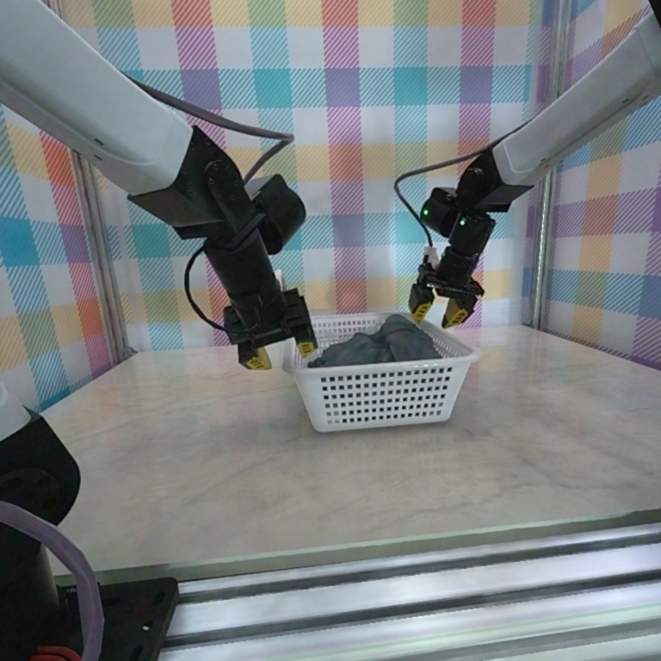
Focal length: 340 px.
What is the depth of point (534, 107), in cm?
92.4
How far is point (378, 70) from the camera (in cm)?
87.0
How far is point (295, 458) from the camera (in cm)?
42.3
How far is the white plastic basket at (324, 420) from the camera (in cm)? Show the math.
Physical size ≈ 22.4 cm
Edges: (294, 375), (469, 364)
Apparent size = √((469 - 294)² + (375 - 364)²) = 175 px
Distance from the camera = focal length × physical size / apparent size = 340 × 22.4 / 175 = 43.5 cm
